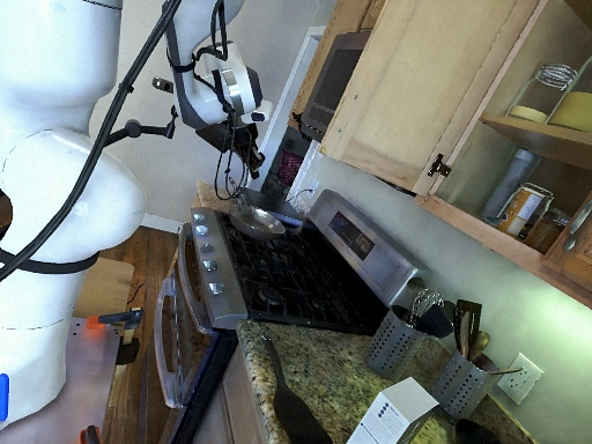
Which is nearest the camera out of the oven door at [163, 362] and point [342, 354]?
Point [342, 354]
Between the orange can at [517, 215] and point [285, 217], how far is it?
About 118.0 cm
Looking at this photo, is the salt box at [387, 415] farther from the camera than the cabinet door at [452, 72]?
No
